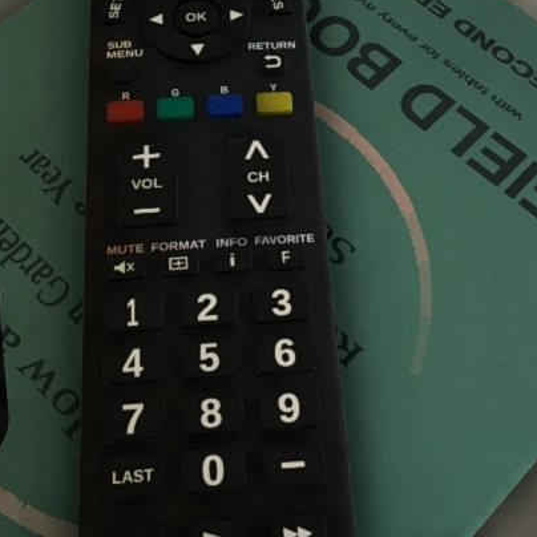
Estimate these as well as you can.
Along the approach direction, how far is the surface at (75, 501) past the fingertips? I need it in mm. 56 millimetres
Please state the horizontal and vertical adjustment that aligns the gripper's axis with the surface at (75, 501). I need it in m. 0.044 metres to the left, 0.061 metres down
